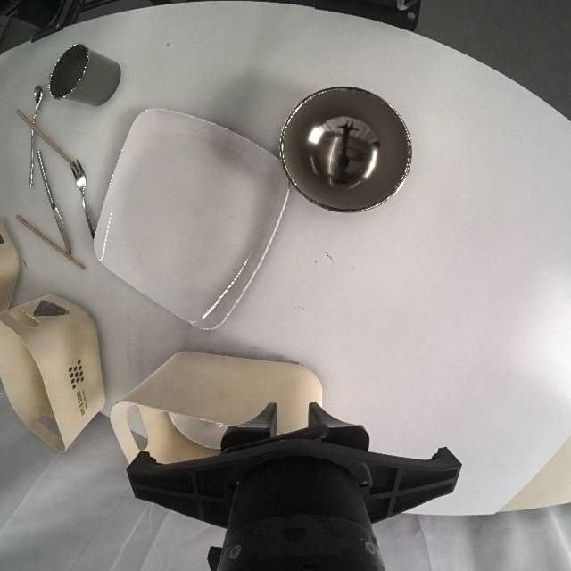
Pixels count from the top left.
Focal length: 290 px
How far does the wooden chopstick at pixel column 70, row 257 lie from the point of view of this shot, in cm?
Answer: I'd estimate 38.4 centimetres.
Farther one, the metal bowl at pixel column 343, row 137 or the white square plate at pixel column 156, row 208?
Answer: Looks like the white square plate.
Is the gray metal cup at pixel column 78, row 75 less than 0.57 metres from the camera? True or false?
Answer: True.
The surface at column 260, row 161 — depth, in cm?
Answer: I'd estimate 29.4 centimetres.
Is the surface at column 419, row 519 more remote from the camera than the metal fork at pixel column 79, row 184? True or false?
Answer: True.
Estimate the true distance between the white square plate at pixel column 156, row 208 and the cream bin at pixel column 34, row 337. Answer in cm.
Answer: Estimated: 25.4 centimetres.
